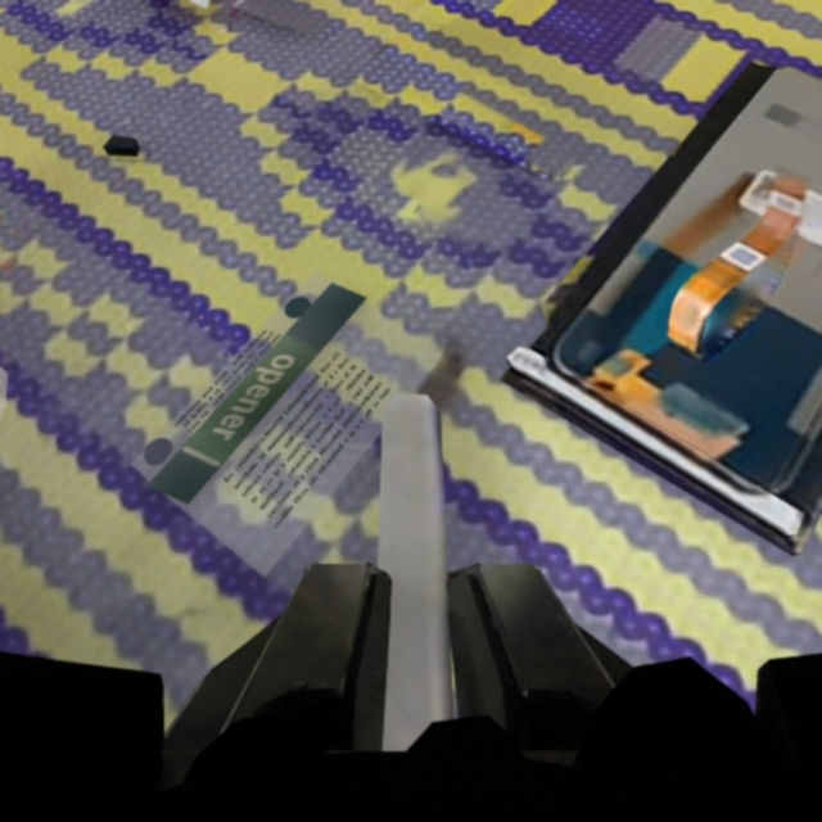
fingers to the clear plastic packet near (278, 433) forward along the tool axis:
0.07 m.
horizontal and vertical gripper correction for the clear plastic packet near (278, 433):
Left: 0.04 m, then up: 0.02 m.
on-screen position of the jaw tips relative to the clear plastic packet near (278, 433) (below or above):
Below.
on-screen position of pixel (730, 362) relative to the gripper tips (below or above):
Above.
